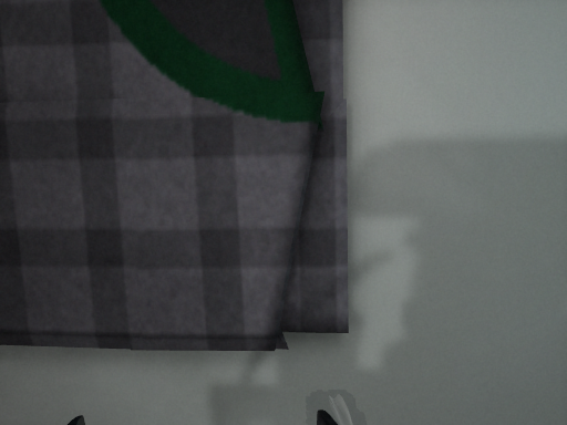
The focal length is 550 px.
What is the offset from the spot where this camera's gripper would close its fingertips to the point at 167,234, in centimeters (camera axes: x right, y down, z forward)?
(-2.7, -3.4, 9.2)

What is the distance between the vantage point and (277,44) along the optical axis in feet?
0.591

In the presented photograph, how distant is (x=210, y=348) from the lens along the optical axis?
0.201 m

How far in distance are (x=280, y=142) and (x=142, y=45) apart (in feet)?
0.188

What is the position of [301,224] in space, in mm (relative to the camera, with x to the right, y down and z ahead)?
(7, 4, 197)

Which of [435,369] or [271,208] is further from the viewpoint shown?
[435,369]

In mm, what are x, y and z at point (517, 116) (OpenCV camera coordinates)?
(82, -33, 190)

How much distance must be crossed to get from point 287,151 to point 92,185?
70mm

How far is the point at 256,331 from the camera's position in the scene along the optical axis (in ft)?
0.645

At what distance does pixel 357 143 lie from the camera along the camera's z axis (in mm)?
198

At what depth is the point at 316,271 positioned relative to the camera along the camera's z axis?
0.199m

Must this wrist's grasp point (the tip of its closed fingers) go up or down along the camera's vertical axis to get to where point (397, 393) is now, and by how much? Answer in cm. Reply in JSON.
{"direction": "down", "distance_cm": 2.9}

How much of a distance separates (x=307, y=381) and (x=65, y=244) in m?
0.107

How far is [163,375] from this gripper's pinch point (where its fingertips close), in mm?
131

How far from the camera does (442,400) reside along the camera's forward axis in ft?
0.699

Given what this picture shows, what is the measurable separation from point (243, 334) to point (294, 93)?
8.7cm

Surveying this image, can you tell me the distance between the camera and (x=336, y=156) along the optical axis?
0.628 ft

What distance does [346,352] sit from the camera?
214 mm

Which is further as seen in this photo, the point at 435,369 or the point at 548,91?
the point at 435,369

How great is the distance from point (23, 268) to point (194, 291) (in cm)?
6.5

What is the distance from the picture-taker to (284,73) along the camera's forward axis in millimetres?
181

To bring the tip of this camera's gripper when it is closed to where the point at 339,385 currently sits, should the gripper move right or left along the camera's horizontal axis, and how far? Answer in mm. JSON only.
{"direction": "right", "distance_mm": 37}

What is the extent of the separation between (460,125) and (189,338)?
0.124m

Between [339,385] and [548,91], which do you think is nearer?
[548,91]

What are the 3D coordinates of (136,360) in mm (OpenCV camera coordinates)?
(-60, 61, 224)
